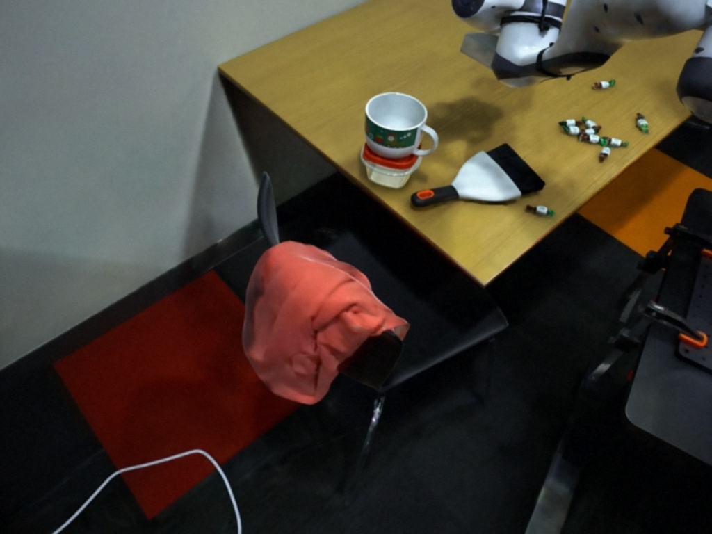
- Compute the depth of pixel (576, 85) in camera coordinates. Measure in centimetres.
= 139.2
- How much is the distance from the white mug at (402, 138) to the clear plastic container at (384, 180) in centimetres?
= 12.1
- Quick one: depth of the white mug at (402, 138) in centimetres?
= 101.0
